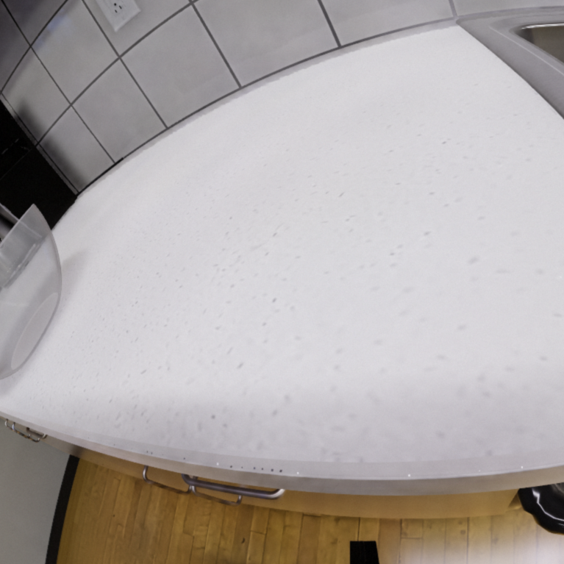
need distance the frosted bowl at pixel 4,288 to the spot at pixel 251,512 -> 1009 millimeters
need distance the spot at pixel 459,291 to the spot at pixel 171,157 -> 452 millimeters
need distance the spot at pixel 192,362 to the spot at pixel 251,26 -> 605 millimeters
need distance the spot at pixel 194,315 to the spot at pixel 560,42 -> 543 millimeters
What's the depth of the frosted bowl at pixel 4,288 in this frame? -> 234 millimeters
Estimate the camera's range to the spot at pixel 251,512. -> 944 millimeters
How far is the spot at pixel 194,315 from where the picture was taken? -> 172 millimeters
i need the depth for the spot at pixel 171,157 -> 462 millimeters
